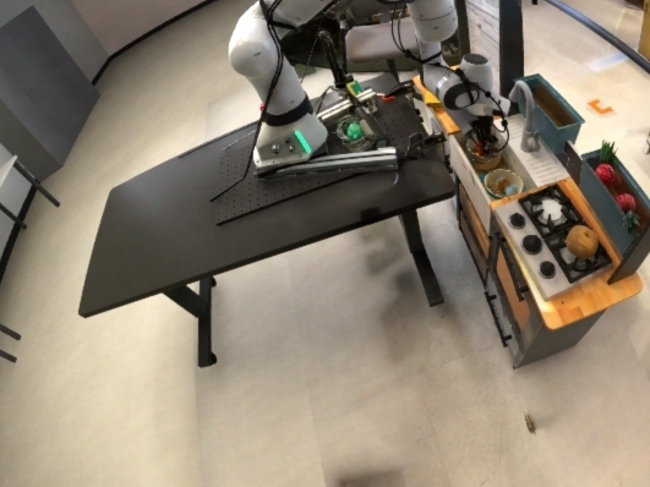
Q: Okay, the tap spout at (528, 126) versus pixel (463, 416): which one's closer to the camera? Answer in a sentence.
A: Weighing the tap spout at (528, 126) against pixel (463, 416) for camera distance, the nearer is the tap spout at (528, 126).
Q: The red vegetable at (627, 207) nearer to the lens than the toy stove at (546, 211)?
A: Yes.
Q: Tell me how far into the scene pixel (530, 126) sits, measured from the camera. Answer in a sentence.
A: Looking through the camera, pixel (530, 126) is about 0.952 m away.
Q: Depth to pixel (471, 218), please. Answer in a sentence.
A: The distance from the camera to pixel (471, 218) is 1.321 m.
